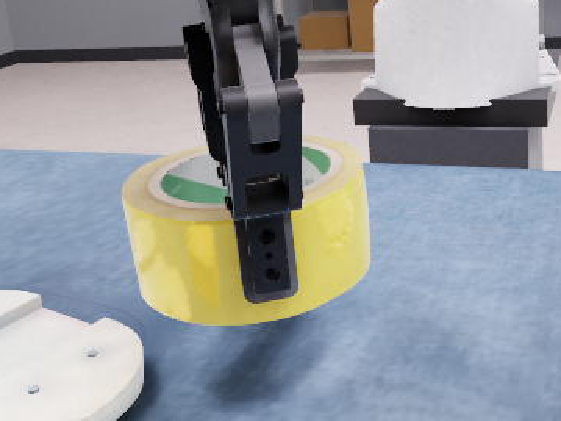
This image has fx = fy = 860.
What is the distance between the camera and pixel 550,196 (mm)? 567 millimeters
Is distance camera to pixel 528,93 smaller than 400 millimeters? No
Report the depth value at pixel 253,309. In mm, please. 354 millimeters
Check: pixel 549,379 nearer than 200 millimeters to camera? No
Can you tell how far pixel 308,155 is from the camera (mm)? 415 millimeters
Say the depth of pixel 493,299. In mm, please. 447 millimeters
